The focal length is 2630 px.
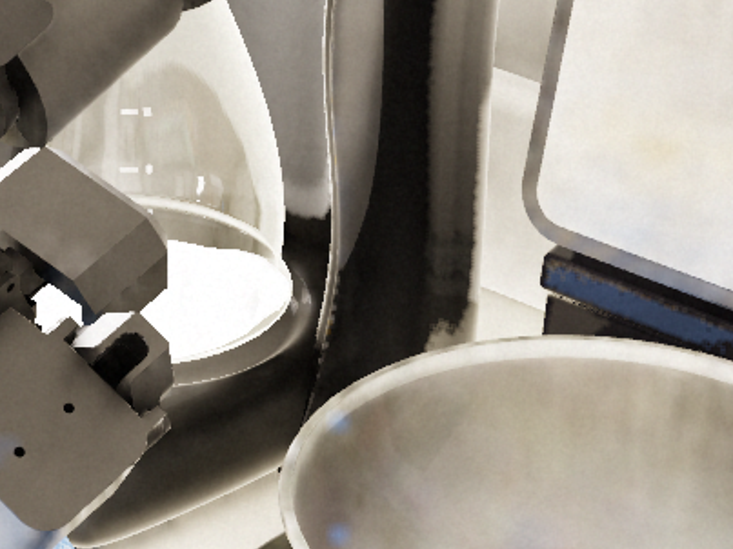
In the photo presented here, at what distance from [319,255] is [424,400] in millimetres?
257

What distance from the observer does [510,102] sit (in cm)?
116.0

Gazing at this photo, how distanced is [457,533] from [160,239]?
0.142 meters

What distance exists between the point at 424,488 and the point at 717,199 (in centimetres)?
16.4

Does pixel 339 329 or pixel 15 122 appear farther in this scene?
pixel 339 329

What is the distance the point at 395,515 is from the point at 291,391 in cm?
17.4

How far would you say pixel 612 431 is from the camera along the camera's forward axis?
34.04 inches

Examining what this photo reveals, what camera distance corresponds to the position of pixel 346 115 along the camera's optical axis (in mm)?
976

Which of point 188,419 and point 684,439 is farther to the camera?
point 188,419

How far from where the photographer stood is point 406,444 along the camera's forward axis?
0.844 metres

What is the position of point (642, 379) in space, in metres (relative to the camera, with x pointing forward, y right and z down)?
(0.858, 0.090, 0.034)

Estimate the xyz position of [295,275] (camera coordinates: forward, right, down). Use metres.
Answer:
(1.077, -0.029, 0.000)

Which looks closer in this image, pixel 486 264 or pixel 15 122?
pixel 15 122

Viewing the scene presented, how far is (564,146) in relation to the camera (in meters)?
0.968

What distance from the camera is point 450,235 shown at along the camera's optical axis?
1.049m

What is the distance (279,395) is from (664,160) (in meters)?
0.178

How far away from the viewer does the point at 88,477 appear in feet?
2.428

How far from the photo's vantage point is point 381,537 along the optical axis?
844mm

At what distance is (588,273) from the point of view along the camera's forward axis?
3.283 ft

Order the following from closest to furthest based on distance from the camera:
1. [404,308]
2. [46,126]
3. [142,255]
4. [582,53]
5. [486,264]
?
1. [46,126]
2. [142,255]
3. [582,53]
4. [404,308]
5. [486,264]

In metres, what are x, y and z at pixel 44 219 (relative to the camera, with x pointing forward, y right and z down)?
(0.813, -0.099, -0.017)

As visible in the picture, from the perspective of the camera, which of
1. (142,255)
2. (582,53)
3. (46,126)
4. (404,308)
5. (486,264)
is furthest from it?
(486,264)

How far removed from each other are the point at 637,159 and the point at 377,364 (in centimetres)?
14.7
